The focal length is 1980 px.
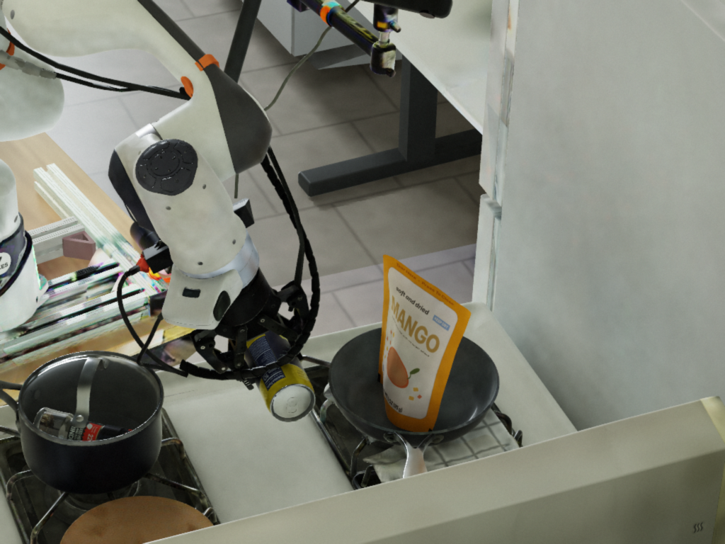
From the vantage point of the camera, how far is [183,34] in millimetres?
2195

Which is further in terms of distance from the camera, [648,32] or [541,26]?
[541,26]

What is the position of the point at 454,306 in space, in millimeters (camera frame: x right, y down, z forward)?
(106, 40, 2273)

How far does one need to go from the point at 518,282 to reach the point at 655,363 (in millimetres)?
365

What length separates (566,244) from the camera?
2432 millimetres

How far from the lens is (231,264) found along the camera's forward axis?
213.3 centimetres

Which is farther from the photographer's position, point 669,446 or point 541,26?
point 541,26

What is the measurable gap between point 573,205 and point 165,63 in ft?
1.742

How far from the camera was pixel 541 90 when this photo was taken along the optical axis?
2.411 meters

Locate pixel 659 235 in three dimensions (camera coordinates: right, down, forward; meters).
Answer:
(0.330, -0.041, 2.195)

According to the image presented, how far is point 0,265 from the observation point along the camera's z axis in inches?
106.96

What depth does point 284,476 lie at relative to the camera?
236.5 cm

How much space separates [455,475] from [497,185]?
710mm

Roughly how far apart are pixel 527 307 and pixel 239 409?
409mm

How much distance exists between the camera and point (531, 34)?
2406 mm

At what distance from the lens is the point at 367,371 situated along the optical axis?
8.051ft

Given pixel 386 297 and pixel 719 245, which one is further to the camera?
pixel 386 297
